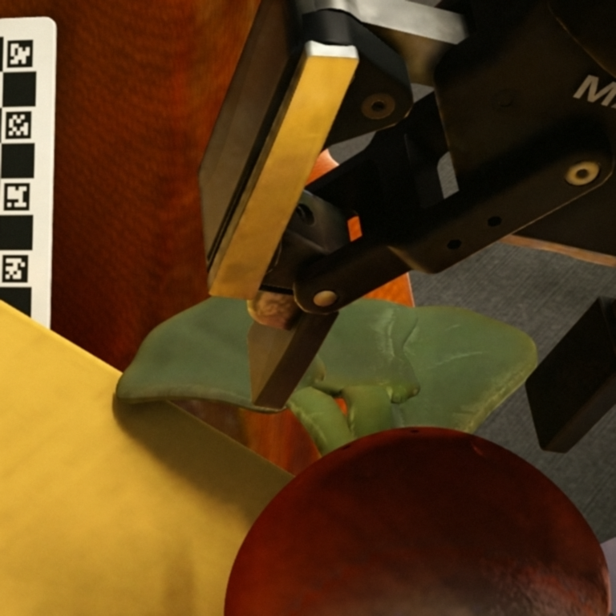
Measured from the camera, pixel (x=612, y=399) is 29 centimeters away.
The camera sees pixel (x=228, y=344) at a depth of 35 centimeters.
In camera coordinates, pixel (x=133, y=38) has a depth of 68 centimeters.
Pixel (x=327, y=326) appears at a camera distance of 26 centimeters.
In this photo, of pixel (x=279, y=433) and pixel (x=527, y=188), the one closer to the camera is pixel (x=527, y=188).
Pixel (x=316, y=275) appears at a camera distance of 24 centimeters.
